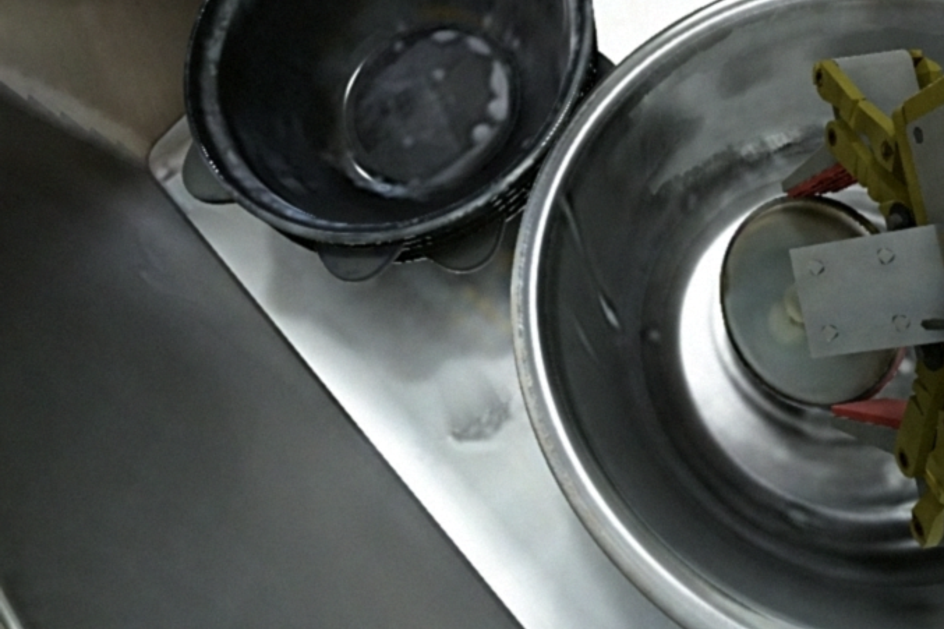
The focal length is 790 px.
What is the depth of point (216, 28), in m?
0.390
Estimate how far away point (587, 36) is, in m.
0.341
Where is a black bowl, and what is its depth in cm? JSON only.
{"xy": [336, 2], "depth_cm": 43.5}
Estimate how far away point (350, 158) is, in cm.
42.7
